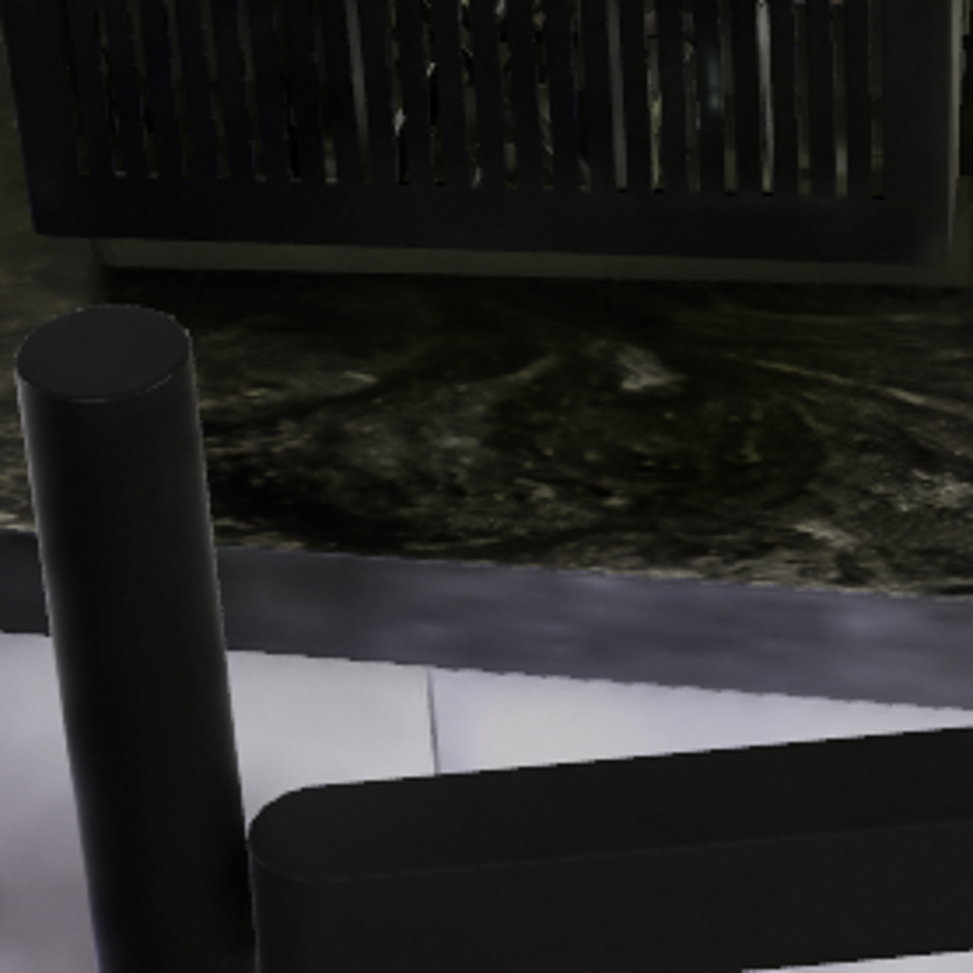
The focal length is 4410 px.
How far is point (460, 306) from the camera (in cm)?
130.1
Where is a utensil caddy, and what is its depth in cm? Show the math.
Position in the image: (852, 141)
Edges: (0, 23), (958, 39)
Size in the image = sqrt((958 - 0)^2 + (39 - 23)^2) = 958 px
Actual size: about 26.3 cm
Depth = focal length * actual size / size in the image = 4410 * 26.3 / 958 = 121.1 cm
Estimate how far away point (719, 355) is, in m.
1.266
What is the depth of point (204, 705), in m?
0.651
